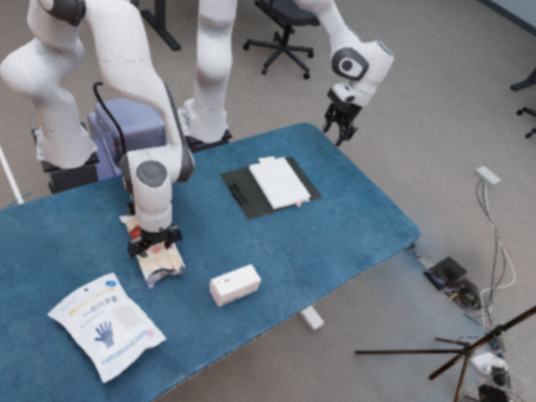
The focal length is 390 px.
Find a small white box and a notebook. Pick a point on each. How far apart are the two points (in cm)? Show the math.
Small white box: pixel (233, 289), depth: about 108.6 cm
Notebook: pixel (276, 180), depth: about 144.5 cm
Offset across the image: about 36.9 cm
Depth offset = 144.5 - 108.6 = 35.9 cm
Distance = sqrt(offset across the image^2 + depth offset^2) = sqrt(36.9^2 + 35.9^2) = 51.5 cm
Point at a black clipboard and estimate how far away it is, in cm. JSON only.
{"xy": [243, 185], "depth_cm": 141.6}
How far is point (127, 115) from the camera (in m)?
1.47
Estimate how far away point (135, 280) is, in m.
1.11
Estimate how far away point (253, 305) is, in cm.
114.1
